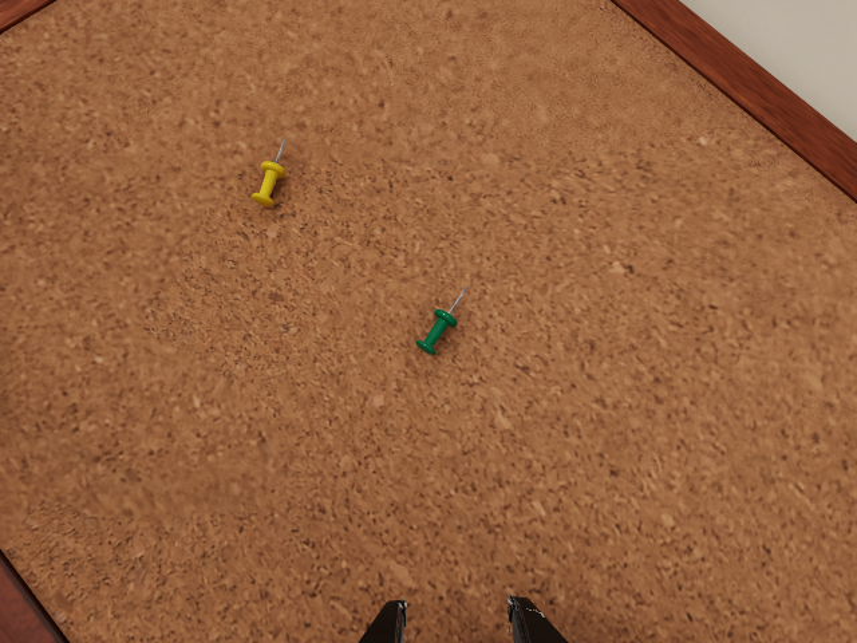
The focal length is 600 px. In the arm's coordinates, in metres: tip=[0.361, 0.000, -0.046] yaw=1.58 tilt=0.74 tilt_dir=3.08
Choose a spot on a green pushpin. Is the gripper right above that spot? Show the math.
Green pushpin: pixel (434, 336)
Going straight down, the gripper lands at: (440, 581)
Error right in the picture ≈ -0.001 m
Error up in the picture ≈ 0.067 m
Picture right, in the arm's axes = (cos(yaw), sin(yaw)) = (cos(1.58), sin(1.58)) = (-0.009, 1.000)
Picture up, in the arm's axes = (-sin(yaw), cos(yaw)) = (-1.000, -0.009)
Move = error right × picture right + error up × picture up = -0.001 × (-0.009, 1.000) + 0.067 × (-1.000, -0.009) = (-0.067, -0.002) m
New position = tip + move = (0.361, 0.000) + (-0.067, -0.002) = (0.294, -0.002) m
Distance to move = √((-0.067)² + (-0.002)²) = 0.067 m
Lined up (within 0.02 m)? 0.067 ≥ 0.02, so no
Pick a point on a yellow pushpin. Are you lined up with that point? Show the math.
Yellow pushpin: pixel (268, 182)
Going straight down, the gripper lands at: (440, 581)
Error right in the picture ≈ -0.053 m
Error up in the picture ≈ 0.115 m
Picture right, in the arm's axes = (cos(yaw), sin(yaw)) = (cos(1.58), sin(1.58)) = (-0.009, 1.000)
Picture up, in the arm's axes = (-sin(yaw), cos(yaw)) = (-1.000, -0.009)
Move = error right × picture right + error up × picture up = -0.053 × (-0.009, 1.000) + 0.115 × (-1.000, -0.009) = (-0.115, -0.054) m
New position = tip + move = (0.361, 0.000) + (-0.115, -0.054) = (0.246, -0.054) m
Distance to move = √((-0.115)² + (-0.054)²) = 0.127 m
Lined up (within 0.02 m)? 0.127 ≥ 0.02, so no
